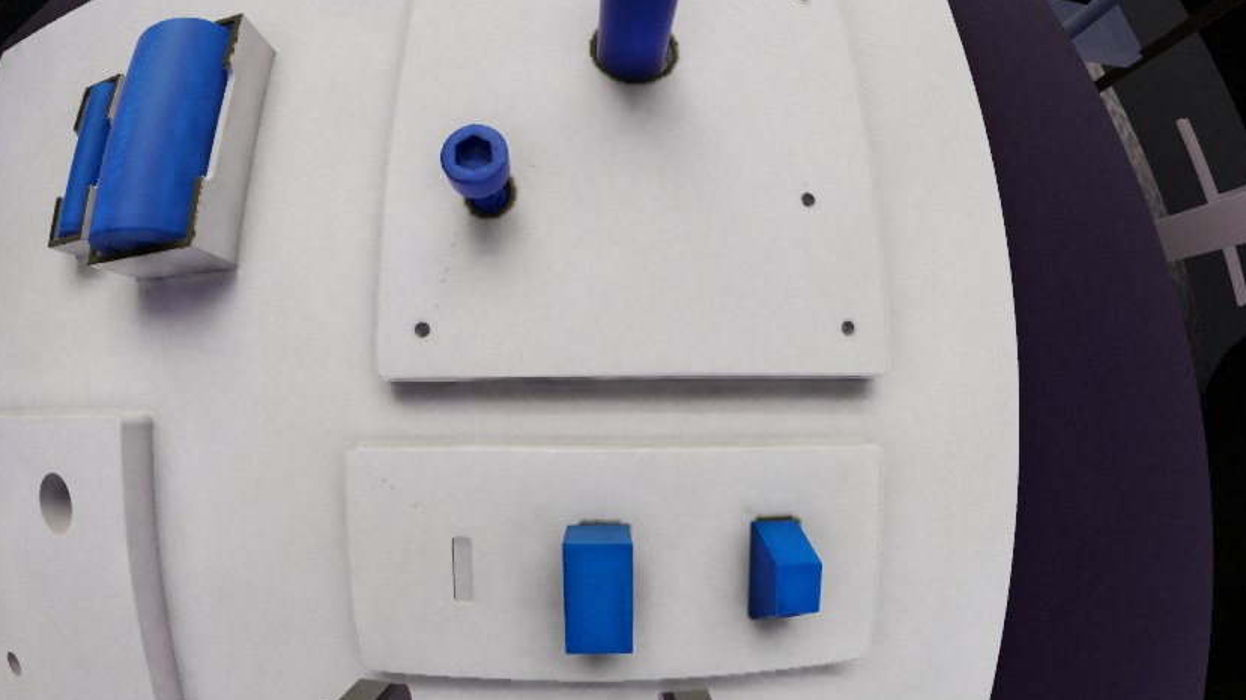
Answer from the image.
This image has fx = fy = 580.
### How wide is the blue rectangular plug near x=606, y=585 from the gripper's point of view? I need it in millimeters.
12 millimeters

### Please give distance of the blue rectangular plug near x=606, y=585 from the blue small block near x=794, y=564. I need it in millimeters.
34 millimeters

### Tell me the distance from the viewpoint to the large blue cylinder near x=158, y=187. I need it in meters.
0.095 meters

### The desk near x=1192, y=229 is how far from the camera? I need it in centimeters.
67.9 centimeters

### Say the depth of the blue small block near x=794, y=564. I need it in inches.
3.8 inches

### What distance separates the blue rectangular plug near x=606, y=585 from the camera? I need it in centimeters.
9.7 centimeters

